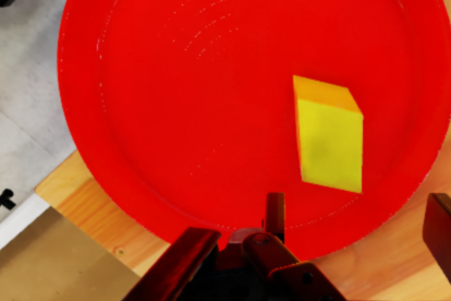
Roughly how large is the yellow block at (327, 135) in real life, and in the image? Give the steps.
Physical span ≈ 5.2 cm
Edge pixels: (327, 82), (327, 186)
Span in pixels = 186 - 82 = 104 px
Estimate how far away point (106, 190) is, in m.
0.21
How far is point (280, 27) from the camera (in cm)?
19.0
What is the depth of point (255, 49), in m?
0.20
